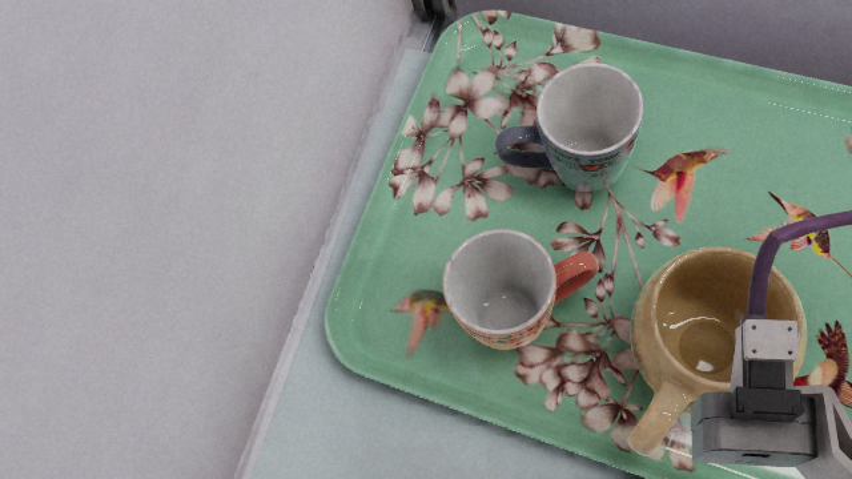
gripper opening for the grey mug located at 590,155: 0.070 metres
